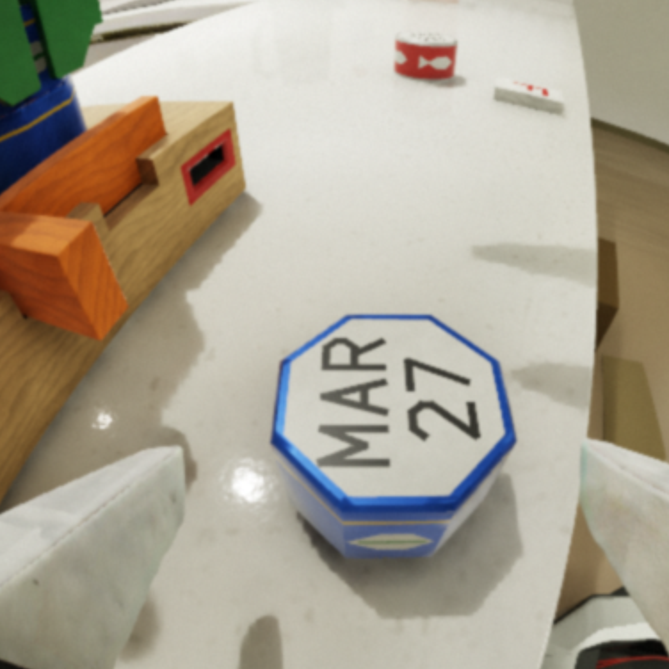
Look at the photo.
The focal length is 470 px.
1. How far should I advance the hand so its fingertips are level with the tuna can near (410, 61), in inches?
Roughly 11.8 in.
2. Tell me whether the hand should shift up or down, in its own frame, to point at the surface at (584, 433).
Down.
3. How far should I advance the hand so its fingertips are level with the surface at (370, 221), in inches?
Roughly 5.5 in.
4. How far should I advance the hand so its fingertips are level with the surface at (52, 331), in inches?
Roughly 2.1 in.
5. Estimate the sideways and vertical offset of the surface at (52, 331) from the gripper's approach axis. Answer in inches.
Left by 4.1 in, then up by 0.9 in.
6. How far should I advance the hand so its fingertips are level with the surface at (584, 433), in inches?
Roughly 2.1 in.
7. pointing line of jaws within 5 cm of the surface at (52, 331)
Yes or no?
No.
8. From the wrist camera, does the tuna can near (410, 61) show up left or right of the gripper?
Right.
